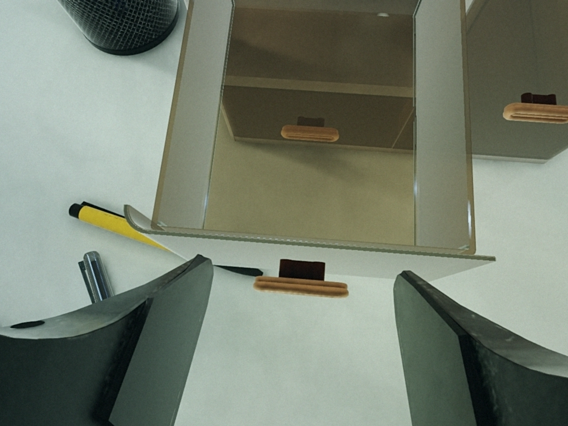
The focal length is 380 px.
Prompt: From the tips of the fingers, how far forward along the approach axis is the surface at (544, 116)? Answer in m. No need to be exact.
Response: About 0.09 m, forward only.

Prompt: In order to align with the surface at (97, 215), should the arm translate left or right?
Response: Should be left.

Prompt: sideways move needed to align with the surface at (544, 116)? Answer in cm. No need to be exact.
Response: From here, 12 cm to the right.

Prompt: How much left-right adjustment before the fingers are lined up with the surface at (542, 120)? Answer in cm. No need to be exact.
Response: Around 12 cm to the right.

